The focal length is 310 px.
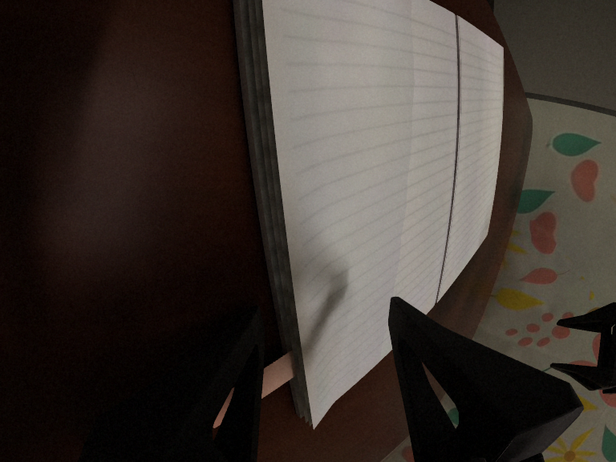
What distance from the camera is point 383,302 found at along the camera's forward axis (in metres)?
0.162

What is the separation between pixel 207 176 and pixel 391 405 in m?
0.310

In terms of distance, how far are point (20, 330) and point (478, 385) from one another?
113mm

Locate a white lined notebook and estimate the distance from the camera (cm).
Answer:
[372, 141], 11.5 cm

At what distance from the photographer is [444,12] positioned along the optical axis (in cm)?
12.7

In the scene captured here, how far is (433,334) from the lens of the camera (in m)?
0.074

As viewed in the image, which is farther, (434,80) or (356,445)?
(356,445)

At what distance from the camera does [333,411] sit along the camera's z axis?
0.629ft

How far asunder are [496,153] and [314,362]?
270mm

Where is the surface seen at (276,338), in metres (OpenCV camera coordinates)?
(-0.014, 0.047, 0.127)

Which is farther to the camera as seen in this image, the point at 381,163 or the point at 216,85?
the point at 381,163

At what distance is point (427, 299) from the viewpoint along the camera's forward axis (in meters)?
0.211

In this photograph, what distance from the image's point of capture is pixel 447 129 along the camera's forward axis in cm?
15.8

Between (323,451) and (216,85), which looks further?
(323,451)

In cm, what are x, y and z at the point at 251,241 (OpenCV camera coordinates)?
(-1.9, 0.4, 10.3)

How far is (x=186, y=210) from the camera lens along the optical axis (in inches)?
3.31

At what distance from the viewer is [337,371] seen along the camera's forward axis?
0.497ft
